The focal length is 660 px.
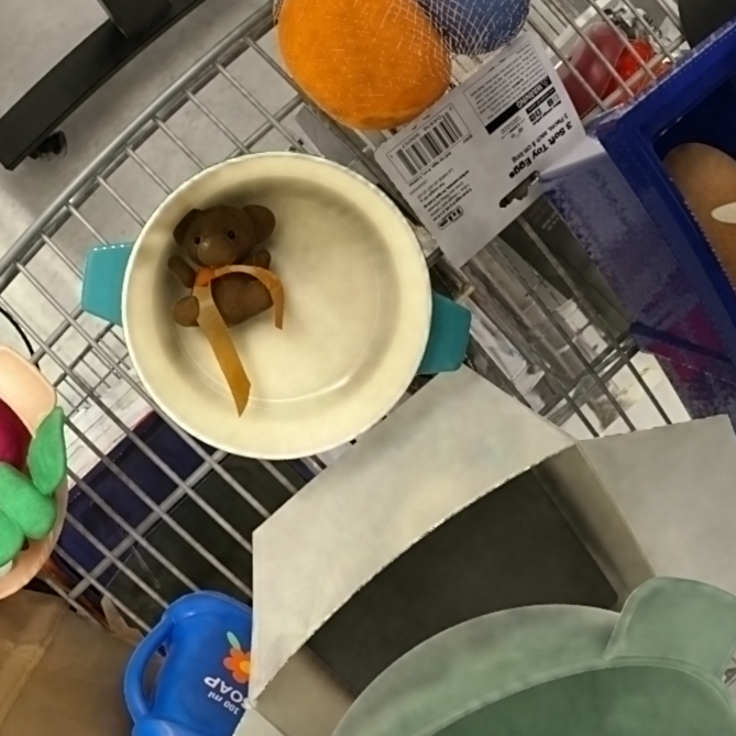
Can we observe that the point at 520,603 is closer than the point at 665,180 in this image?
No

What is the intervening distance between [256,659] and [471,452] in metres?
0.109

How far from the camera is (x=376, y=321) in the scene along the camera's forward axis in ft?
1.058

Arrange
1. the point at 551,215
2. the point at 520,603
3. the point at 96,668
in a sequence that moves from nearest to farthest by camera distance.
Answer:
1. the point at 520,603
2. the point at 96,668
3. the point at 551,215

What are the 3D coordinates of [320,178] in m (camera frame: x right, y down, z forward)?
(-0.020, -0.084, 0.284)

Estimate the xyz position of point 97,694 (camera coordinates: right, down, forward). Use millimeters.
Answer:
(-135, 162, 282)

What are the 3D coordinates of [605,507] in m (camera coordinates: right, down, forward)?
(0.084, 0.048, 0.219)

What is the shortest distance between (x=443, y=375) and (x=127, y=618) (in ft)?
1.935

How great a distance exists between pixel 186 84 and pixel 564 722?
12.25 inches

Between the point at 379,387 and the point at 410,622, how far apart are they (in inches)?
4.13

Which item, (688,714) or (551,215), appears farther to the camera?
(551,215)

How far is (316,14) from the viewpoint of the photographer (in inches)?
9.68

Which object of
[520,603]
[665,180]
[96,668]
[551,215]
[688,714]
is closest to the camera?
[688,714]

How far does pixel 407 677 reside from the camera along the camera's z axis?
13.5 centimetres

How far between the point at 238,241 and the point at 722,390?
22.9cm

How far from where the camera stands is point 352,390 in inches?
12.61

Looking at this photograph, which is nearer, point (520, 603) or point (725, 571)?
point (725, 571)

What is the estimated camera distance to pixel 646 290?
11.15 inches

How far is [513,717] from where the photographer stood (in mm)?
182

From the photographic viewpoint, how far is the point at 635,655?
0.399ft

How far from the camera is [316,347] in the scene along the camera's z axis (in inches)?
12.61

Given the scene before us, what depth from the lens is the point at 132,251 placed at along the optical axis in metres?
0.245

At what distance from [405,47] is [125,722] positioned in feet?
1.107
